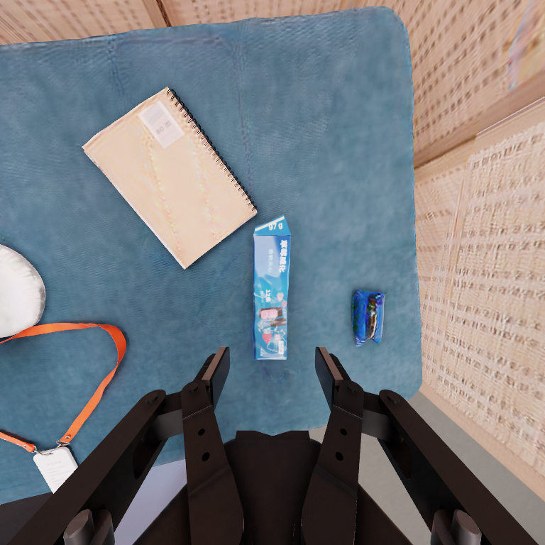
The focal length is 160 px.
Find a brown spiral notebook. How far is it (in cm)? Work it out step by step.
Pixel: (136, 155)
Endpoints: (132, 207), (213, 145)
Size in the image = sqrt((213 - 132)^2 + (207 - 145)^2) = 102 px
Actual size ≈ 15.3 cm
Distance = focal length * actual size / size in the image = 160 * 15.3 / 102 = 24.0 cm
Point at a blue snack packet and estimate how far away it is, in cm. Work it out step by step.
Pixel: (372, 309)
Endpoints: (366, 340), (370, 291)
Size in the image = sqrt((370 - 366)^2 + (340 - 291)^2) = 49 px
Actual size ≈ 9.1 cm
Distance = focal length * actual size / size in the image = 160 * 9.1 / 49 = 29.7 cm
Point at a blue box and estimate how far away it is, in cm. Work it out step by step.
Pixel: (267, 318)
Endpoints: (270, 359), (271, 219)
Size in the image = sqrt((271 - 270)^2 + (359 - 219)^2) = 140 px
Actual size ≈ 22.1 cm
Distance = focal length * actual size / size in the image = 160 * 22.1 / 140 = 25.3 cm
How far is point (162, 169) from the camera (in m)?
0.238
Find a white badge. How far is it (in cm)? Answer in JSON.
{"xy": [52, 462], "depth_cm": 29.0}
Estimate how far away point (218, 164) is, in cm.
24.5
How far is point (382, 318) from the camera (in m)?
0.285
